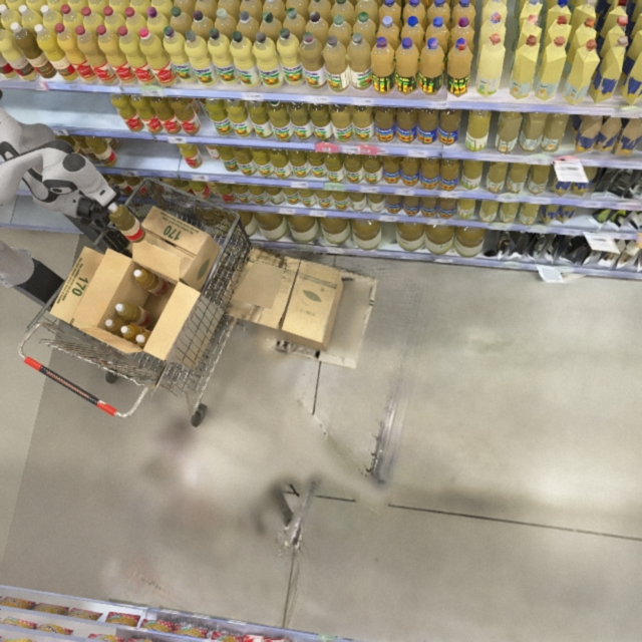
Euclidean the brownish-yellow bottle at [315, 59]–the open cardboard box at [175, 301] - 3.6 ft
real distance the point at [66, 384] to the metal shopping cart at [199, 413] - 3.1 ft
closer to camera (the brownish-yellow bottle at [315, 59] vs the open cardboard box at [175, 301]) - the brownish-yellow bottle
